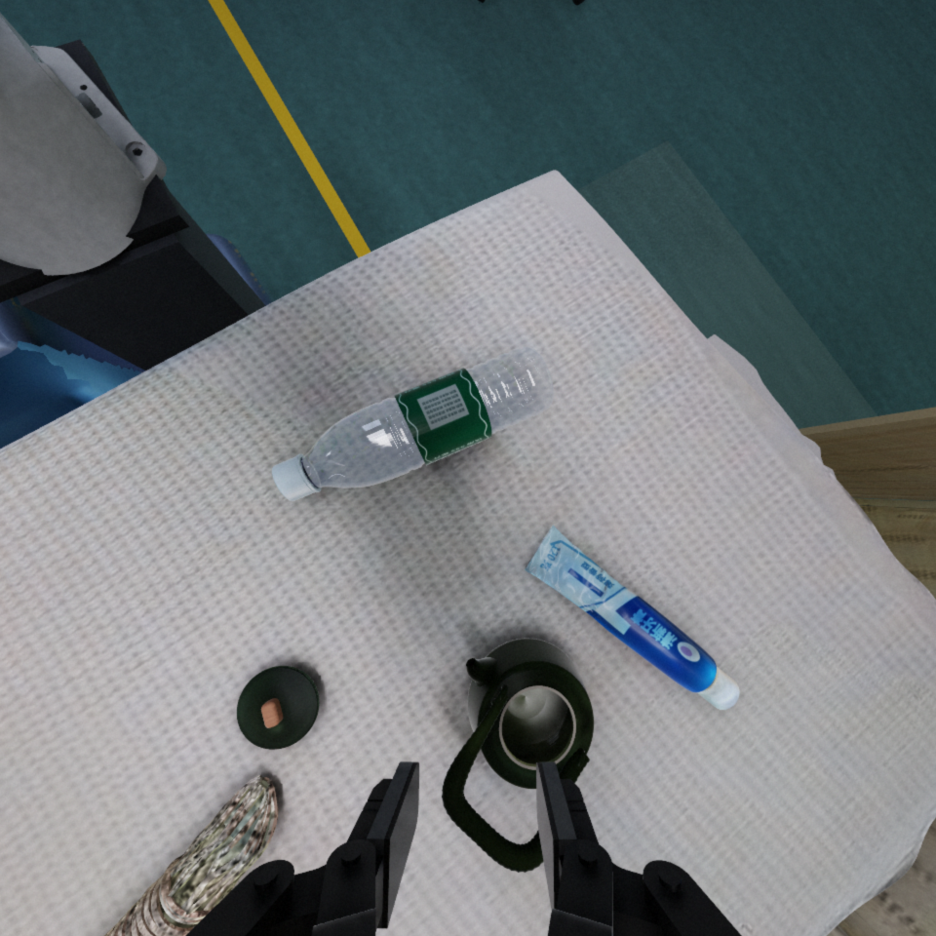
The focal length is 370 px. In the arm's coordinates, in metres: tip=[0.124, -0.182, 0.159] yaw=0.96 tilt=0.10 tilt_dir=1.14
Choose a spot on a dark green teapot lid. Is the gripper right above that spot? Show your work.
Dark green teapot lid: at (267, 717)
Going straight down, the gripper lands at: (467, 663)
Gap right in the image ~ -0.148 m
Gap up in the image ~ -0.041 m
Image right, in the arm's axes = (cos(yaw), sin(yaw)) = (cos(0.96), sin(0.96)) = (0.574, 0.819)
Image up, in the arm's axes = (-sin(yaw), cos(yaw)) = (-0.819, 0.574)
Move = gap right * image right + gap up * image up = -0.148 * (0.574, 0.819) + (-0.041) * (-0.819, 0.574) = (-0.051, -0.145) m
New position = tip + move = (0.124, -0.182) + (-0.051, -0.145) = (0.073, -0.327) m
Length of the move = sqrt((-0.051)**2 + (-0.145)**2) = 0.154 m
Lined up (within 0.02 m)? 0.154 >= 0.02, so no
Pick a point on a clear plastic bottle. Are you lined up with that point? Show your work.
Clear plastic bottle: at (368, 432)
Going straight down, the gripper lands at: (467, 663)
Gap right in the image ~ -0.077 m
Gap up in the image ~ 0.169 m
Image right, in the arm's axes = (cos(yaw), sin(yaw)) = (cos(0.96), sin(0.96)) = (0.574, 0.819)
Image up, in the arm's axes = (-sin(yaw), cos(yaw)) = (-0.819, 0.574)
Move = gap right * image right + gap up * image up = -0.077 * (0.574, 0.819) + 0.169 * (-0.819, 0.574) = (-0.183, 0.034) m
New position = tip + move = (0.124, -0.182) + (-0.183, 0.034) = (-0.059, -0.148) m
Length of the move = sqrt((-0.183)**2 + 0.034**2) = 0.186 m
Lined up (within 0.02 m)? 0.186 >= 0.02, so no
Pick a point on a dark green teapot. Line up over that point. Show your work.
Dark green teapot: at (548, 707)
Going straight down, the gripper lands at: (467, 663)
Gap right in the image ~ 0.071 m
Gap up in the image ~ -0.052 m
Image right, in the arm's axes = (cos(yaw), sin(yaw)) = (cos(0.96), sin(0.96)) = (0.574, 0.819)
Image up, in the arm's axes = (-sin(yaw), cos(yaw)) = (-0.819, 0.574)
Move = gap right * image right + gap up * image up = 0.071 * (0.574, 0.819) + (-0.052) * (-0.819, 0.574) = (0.083, 0.028) m
New position = tip + move = (0.124, -0.182) + (0.083, 0.028) = (0.207, -0.154) m
Length of the move = sqrt(0.083**2 + 0.028**2) = 0.088 m
Lined up already (within 0.02 m)? 0.088 >= 0.02, so no
